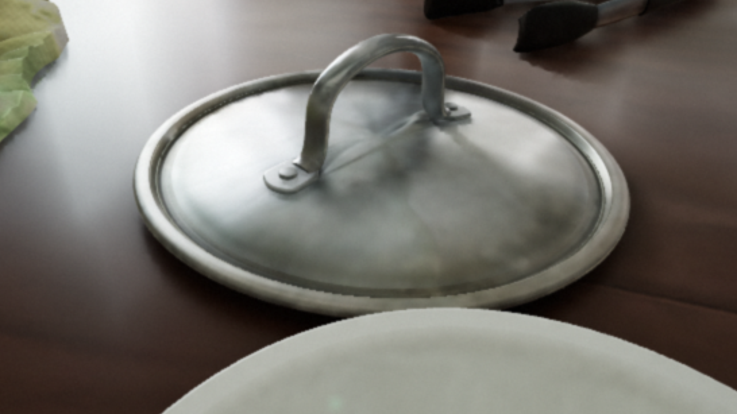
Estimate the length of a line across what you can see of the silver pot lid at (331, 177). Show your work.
Physical size ≈ 18.7 cm
Edges: (132, 187), (618, 164)
Size in pixels = √((618 − 132)² + (187 − 164)²) = 487 px
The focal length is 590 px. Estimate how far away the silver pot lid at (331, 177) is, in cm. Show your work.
Distance = focal length × physical size / size in pixels = 590 × 18.7 / 487 = 22.7 cm
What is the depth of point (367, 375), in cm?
11.6
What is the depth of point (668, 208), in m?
0.22
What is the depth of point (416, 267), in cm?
17.9
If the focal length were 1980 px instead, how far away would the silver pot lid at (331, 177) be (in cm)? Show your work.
Distance = focal length × physical size / size in pixels = 1980 × 18.7 / 487 = 76.0 cm
